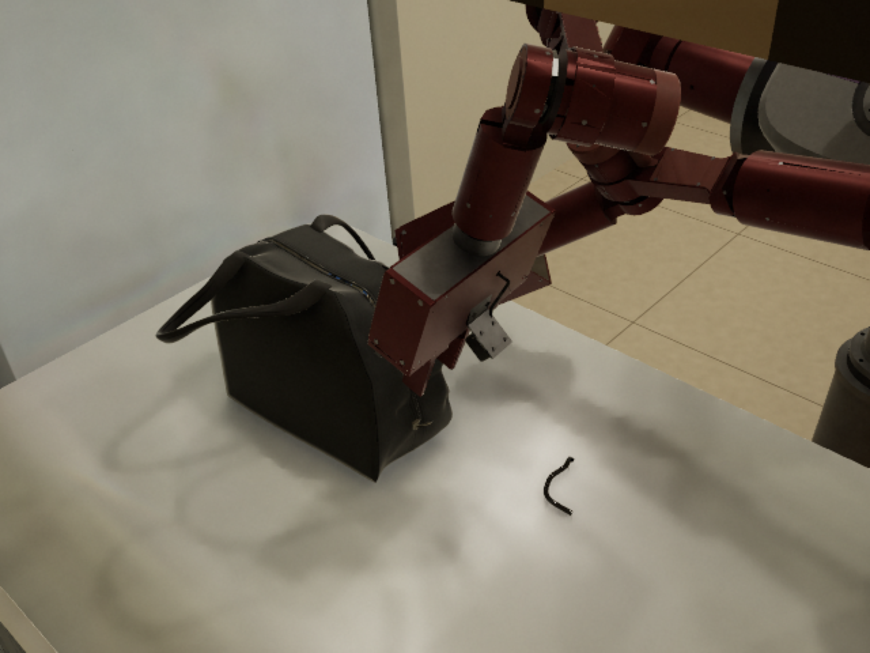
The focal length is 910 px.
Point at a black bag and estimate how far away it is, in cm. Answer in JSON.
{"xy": [288, 339], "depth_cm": 84.9}
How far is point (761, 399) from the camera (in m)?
2.260
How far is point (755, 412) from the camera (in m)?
2.222
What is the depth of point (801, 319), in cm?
251.1
